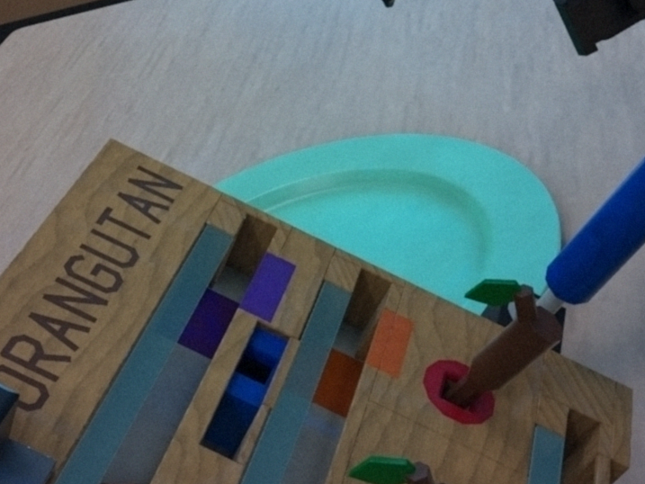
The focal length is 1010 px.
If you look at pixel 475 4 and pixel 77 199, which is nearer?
pixel 77 199

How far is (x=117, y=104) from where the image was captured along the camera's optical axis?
806mm

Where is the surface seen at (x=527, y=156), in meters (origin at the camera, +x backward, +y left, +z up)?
(-0.567, -0.114, 0.047)

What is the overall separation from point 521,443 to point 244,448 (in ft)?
0.271

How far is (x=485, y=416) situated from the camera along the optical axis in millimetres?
287

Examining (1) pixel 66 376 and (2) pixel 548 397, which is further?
(2) pixel 548 397

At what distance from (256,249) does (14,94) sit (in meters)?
0.647

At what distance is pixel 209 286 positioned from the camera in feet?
1.040

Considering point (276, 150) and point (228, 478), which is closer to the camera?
point (228, 478)

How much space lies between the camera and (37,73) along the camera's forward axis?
0.926m

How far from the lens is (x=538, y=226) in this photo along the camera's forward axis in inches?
19.12

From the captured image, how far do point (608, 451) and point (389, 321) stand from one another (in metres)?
0.073

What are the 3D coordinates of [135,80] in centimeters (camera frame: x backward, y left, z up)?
(-83.8, 15.6, 13.4)

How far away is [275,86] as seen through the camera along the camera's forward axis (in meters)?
0.744

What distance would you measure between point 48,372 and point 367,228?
0.313 metres

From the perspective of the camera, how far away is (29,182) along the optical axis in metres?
0.734

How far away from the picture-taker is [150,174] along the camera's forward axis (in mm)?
307
